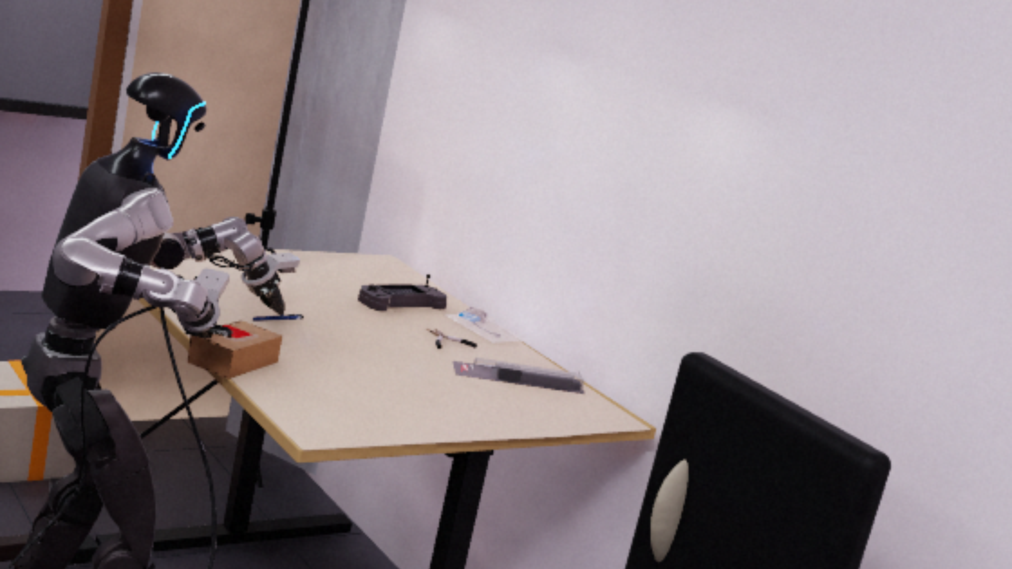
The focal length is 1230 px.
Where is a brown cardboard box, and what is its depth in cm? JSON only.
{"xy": [219, 356], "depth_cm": 227.0}
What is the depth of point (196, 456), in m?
3.711
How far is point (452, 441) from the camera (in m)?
2.222
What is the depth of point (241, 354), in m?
2.284
